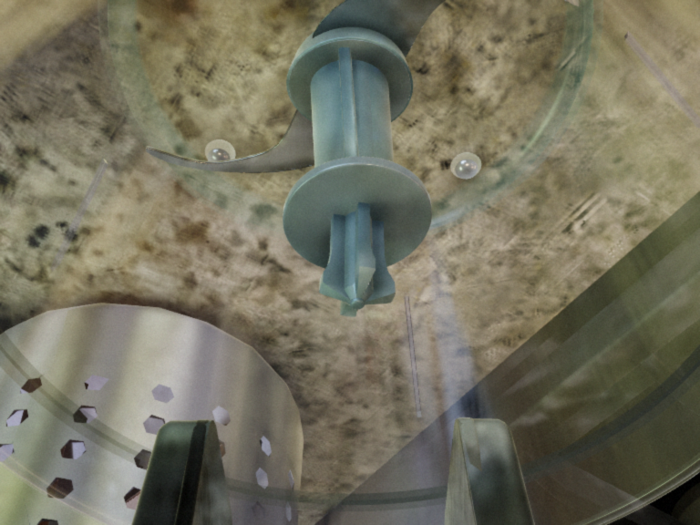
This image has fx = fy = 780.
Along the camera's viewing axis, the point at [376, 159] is 13.3 cm out.
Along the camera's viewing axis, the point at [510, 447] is 8.8 cm out.
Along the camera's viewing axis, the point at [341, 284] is 12.8 cm out.
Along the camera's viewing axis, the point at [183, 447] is 8.7 cm out.
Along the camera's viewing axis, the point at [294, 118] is 18.4 cm out.
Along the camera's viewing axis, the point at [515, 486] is 8.3 cm out.
